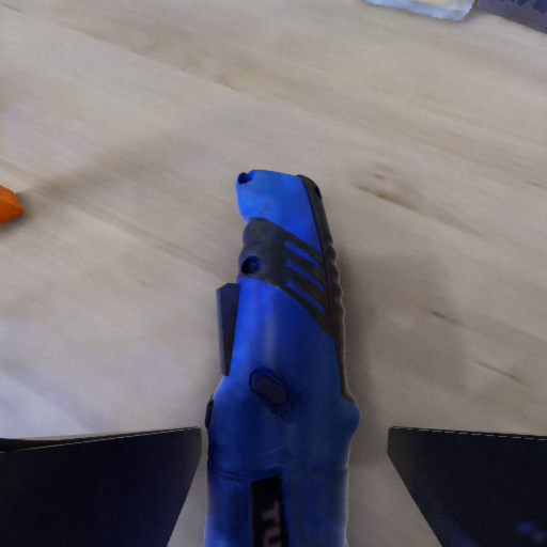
Guess how far the spot at pixel (384, 277) is from the lens. Report lengths in meters. A rough figure will do. The spot at pixel (384, 277) sits about 0.11 m away.
Measure the straight-line distance from the spot at pixel (314, 399) to the spot at pixel (502, 359). Report lengths in meters. A rough figure will do. Just about 0.11 m.
If I'm looking through this camera, how far away is the spot at pixel (358, 96) in meters? A rough figure will do. Maybe 0.15 m.
